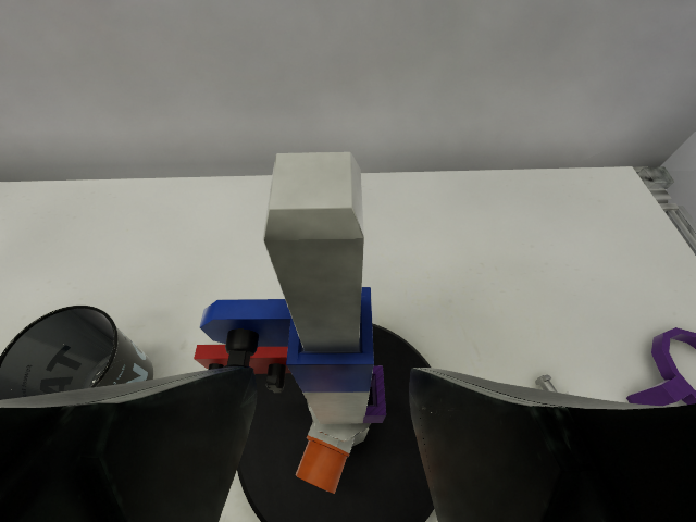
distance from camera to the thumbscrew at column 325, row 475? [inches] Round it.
Roughly 8 in.
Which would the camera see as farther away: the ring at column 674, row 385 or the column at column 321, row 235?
The ring.
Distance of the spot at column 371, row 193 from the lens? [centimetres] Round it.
Roughly 49 cm.
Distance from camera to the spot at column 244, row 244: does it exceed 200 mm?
Yes.
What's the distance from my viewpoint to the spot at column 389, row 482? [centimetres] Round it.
Roughly 27 cm.
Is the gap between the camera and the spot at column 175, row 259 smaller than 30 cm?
No.
